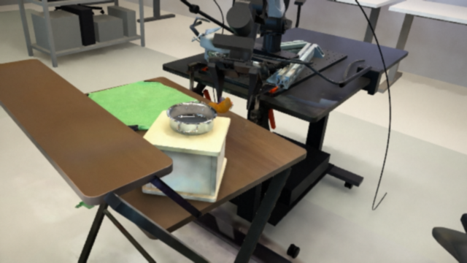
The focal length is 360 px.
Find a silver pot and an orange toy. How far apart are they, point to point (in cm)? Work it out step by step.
Silver pot: pixel (183, 112), depth ≈ 76.2 cm
Orange toy: pixel (222, 103), depth ≈ 91.2 cm
Offset in the image plane ≈ 8.2 cm
Depth offset = 91.2 - 76.2 = 15.0 cm
Total distance = sqrt(offset in the image plane^2 + depth offset^2) = sqrt(8.2^2 + 15.0^2) = 17.1 cm
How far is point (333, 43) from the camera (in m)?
1.739
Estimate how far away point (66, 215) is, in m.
1.633
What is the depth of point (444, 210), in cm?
186.9
